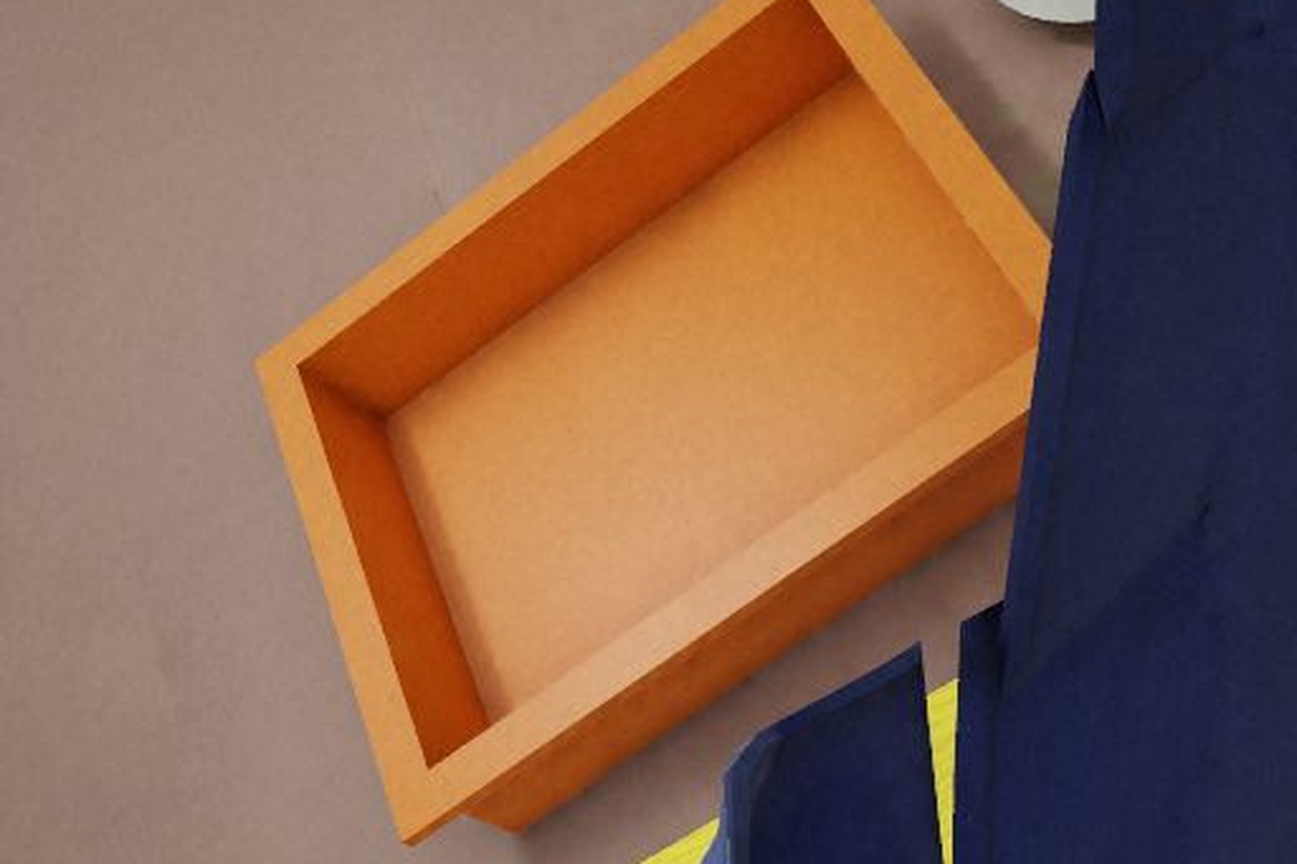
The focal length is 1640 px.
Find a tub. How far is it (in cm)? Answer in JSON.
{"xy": [485, 485], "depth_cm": 82.8}
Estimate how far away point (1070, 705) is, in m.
0.23
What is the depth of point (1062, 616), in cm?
21.1
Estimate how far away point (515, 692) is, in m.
0.77
